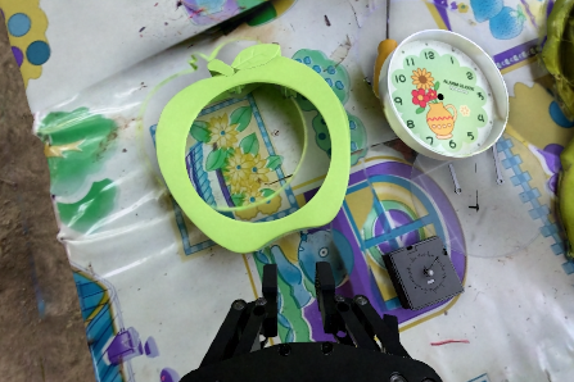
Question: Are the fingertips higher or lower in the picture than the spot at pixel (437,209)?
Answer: Lower

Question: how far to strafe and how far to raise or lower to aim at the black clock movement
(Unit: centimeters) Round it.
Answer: 11 centimetres right and 5 centimetres down

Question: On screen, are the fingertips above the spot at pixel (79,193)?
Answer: No

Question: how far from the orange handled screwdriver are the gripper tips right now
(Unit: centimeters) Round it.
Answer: ~23 centimetres

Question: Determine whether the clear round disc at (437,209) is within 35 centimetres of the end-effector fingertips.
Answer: Yes

